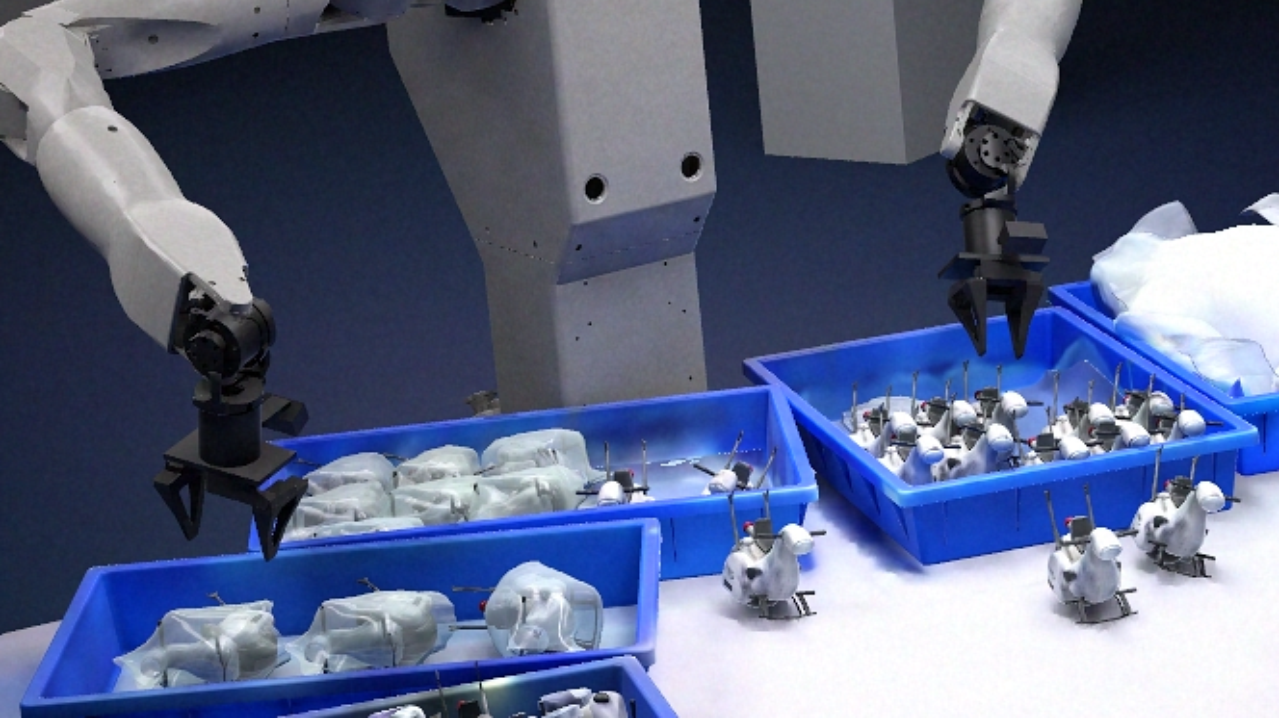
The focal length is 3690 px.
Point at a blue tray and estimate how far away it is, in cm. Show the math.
Position in the image: (640, 684)
Edges: (483, 687), (658, 687)
Size in pixels = 658 - 483 = 175 px
Real size ≈ 15.7 cm
Depth = focal length * real size / size in pixels = 3690 * 15.7 / 175 = 331.0 cm
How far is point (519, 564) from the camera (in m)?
3.574
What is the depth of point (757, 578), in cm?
351.0
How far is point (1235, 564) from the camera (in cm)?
355.2
